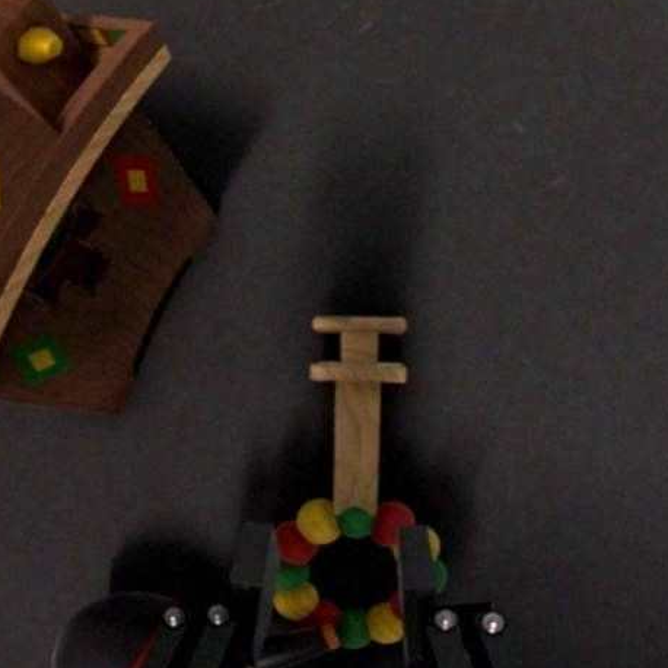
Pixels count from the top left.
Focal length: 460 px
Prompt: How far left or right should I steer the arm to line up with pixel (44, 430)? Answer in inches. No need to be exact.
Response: 5 in left.

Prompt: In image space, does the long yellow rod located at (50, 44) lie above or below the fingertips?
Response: Above.

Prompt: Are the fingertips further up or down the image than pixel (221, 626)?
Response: Up.

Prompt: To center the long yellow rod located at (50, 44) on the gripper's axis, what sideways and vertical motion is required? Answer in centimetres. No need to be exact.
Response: 6 cm left / 12 cm up.

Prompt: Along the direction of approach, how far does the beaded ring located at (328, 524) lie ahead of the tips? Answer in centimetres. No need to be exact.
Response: 2 cm.

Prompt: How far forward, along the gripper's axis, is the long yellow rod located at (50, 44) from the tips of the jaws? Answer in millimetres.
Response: 13 mm.

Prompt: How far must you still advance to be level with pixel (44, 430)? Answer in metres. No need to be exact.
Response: 0.06 m.

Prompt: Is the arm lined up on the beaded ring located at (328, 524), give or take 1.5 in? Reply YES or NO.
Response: YES.

